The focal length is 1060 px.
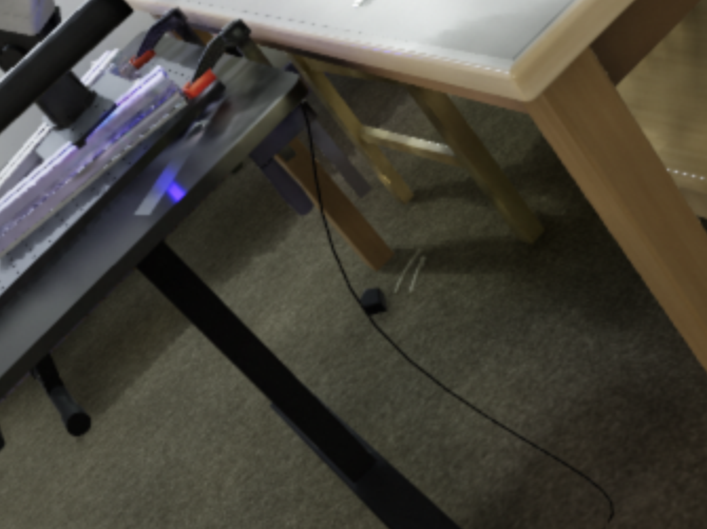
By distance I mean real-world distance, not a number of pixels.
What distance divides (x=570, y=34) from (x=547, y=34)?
17 mm

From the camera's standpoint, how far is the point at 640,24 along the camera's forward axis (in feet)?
2.889

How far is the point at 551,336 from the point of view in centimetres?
173.5

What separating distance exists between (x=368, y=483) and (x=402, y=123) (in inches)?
45.35

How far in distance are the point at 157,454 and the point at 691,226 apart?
1.460 meters

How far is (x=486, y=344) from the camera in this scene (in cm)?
181.1

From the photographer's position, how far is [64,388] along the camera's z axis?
8.299 feet

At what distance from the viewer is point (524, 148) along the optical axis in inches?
84.64

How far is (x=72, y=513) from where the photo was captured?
219.8cm

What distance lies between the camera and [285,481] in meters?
1.864

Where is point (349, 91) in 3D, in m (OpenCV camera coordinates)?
(-0.015, -0.457, 2.822)

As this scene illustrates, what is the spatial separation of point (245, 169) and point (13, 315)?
1.781 m

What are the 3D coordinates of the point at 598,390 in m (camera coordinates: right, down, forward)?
(0.352, 0.185, 1.599)

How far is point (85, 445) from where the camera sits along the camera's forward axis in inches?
92.99

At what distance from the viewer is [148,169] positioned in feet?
3.869

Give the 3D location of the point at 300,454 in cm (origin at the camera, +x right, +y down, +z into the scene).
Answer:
(-9.6, 33.9, 189.3)

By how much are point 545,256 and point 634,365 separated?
1.110ft
